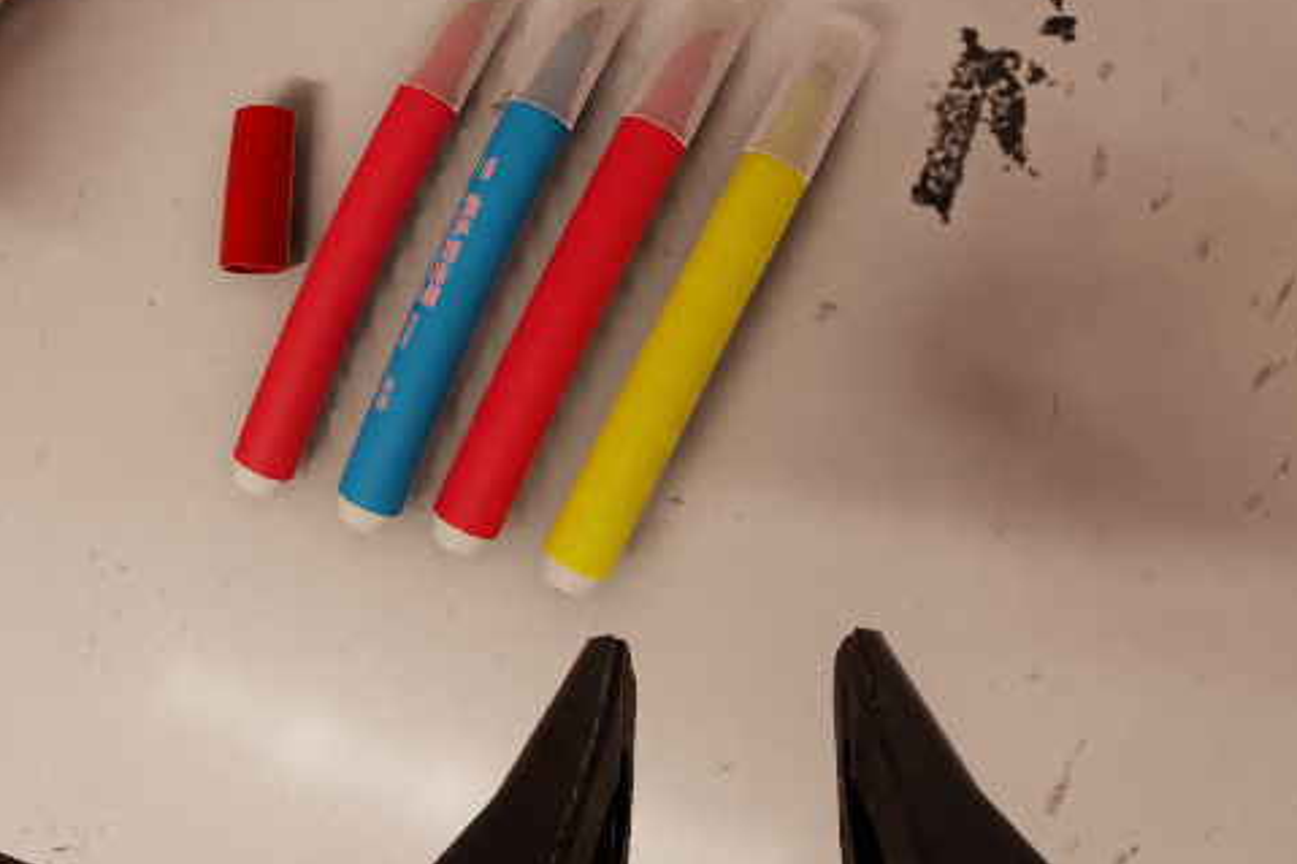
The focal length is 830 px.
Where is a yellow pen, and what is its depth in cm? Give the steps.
Pixel: (672, 356)
Endpoints: (560, 590), (777, 160)
Apparent span = √((777 − 560)² + (590 − 160)²) = 482 px
True span ≈ 9.7 cm
Distance from the camera = focal length × true span / apparent span = 830 × 9.7 / 482 = 16.7 cm
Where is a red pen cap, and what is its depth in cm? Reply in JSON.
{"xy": [266, 144], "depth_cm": 16.6}
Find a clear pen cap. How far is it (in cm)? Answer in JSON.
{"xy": [572, 31], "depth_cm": 16.4}
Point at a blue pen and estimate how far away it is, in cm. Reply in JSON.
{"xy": [431, 326], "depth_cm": 16.3}
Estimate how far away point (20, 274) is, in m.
0.182
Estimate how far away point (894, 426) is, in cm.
17.7
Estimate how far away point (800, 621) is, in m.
0.177
